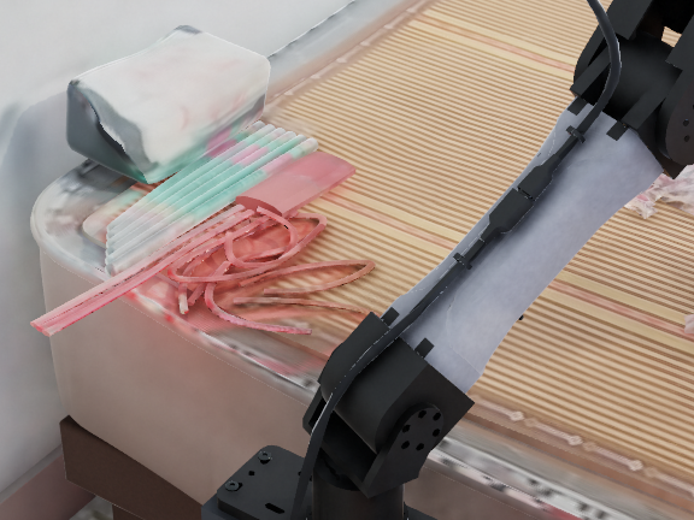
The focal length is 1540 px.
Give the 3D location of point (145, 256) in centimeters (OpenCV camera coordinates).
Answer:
(-16.7, -0.3, 127.4)

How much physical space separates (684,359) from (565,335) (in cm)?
9.5

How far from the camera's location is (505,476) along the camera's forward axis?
1.111 meters

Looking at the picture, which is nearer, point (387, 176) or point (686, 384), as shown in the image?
point (686, 384)

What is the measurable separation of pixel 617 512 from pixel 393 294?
0.951 ft

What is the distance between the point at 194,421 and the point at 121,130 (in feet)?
0.903

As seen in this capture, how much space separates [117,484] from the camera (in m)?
1.467

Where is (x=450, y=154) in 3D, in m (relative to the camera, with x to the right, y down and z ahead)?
(0.099, -0.101, 1.485)

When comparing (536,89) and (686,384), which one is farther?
(536,89)

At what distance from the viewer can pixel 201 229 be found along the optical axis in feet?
4.286

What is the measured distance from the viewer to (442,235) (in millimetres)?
1360

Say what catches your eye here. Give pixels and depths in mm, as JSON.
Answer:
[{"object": "white bag", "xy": [210, 75], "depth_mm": 1443}]

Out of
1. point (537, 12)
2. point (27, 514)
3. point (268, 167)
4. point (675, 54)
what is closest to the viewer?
point (675, 54)

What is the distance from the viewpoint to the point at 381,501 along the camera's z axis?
1009 millimetres

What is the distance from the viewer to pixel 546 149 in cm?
100.1

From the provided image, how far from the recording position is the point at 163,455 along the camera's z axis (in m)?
1.340

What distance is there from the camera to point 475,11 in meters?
1.742

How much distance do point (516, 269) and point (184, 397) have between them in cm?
39.9
